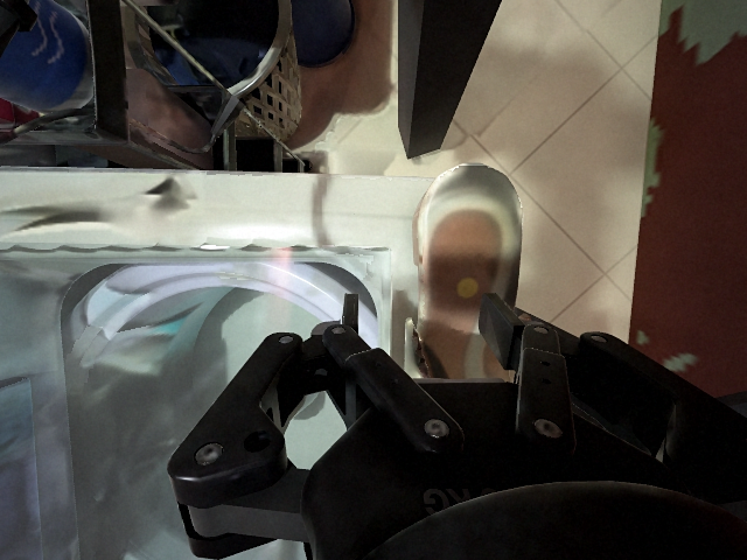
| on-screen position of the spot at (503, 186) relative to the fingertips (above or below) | Above. |
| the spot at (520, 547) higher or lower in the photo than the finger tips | Lower. |
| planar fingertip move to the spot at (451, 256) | Right by 1 in and up by 1 in. |
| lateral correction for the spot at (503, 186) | Right. |
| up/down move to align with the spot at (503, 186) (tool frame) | Up by 2 in. |
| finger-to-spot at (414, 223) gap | 3 in. |
